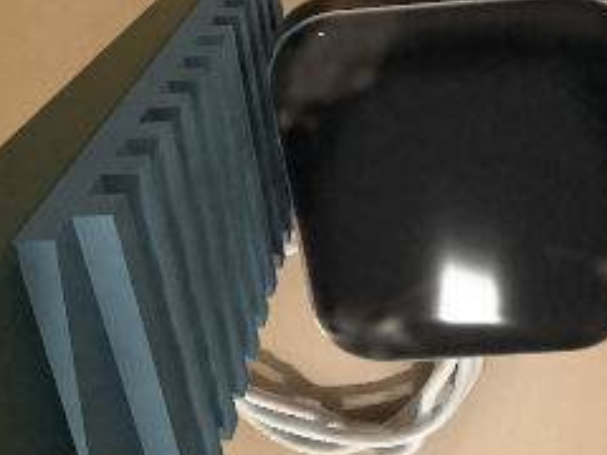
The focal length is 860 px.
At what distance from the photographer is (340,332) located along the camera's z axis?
0.294 ft

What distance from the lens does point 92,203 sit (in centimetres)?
4.5

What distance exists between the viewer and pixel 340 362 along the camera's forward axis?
164mm

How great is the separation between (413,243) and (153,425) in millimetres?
37

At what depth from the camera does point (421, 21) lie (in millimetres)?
70

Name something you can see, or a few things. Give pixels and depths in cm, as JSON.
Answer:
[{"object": "white charger cable", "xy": [287, 420], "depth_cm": 16.6}]

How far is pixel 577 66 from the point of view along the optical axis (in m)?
0.070

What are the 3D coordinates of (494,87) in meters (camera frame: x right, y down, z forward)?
(0.016, -0.012, 0.072)

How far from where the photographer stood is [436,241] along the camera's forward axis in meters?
0.082

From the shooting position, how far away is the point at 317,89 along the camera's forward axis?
0.245 feet

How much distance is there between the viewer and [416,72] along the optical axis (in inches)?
2.84

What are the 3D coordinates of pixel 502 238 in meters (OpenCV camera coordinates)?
(0.019, 0.001, 0.080)
